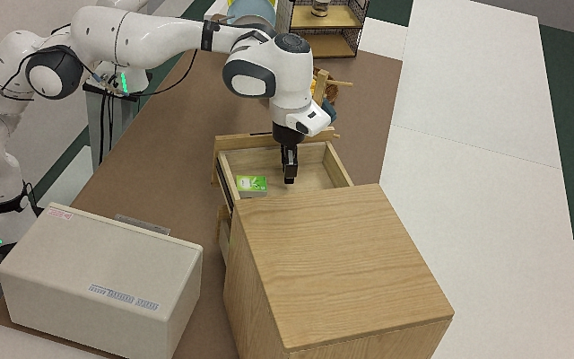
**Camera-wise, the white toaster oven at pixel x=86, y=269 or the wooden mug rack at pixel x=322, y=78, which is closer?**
That would be the white toaster oven.

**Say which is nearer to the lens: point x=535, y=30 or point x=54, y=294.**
That would be point x=54, y=294.

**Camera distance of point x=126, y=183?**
Around 1.68 meters.

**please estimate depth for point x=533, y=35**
2.75 meters from the camera.

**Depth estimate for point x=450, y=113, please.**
It's 2.18 meters away.

